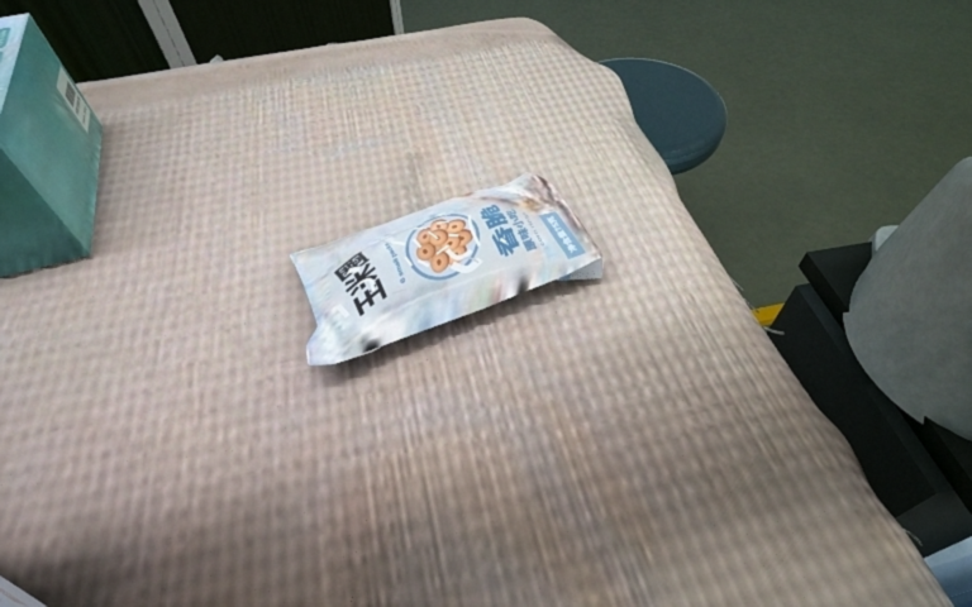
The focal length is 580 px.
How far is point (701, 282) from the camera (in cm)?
37.9
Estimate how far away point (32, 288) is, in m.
0.391
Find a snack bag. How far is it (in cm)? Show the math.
Position in the image: (401, 292)
Opposite edges: (311, 306), (579, 220)
Apparent size = sqrt((579 - 311)^2 + (306 - 220)^2) = 281 px
Physical size: about 17.8 cm
Depth = focal length * physical size / apparent size = 580 * 17.8 / 281 = 36.7 cm
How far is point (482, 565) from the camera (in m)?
0.276
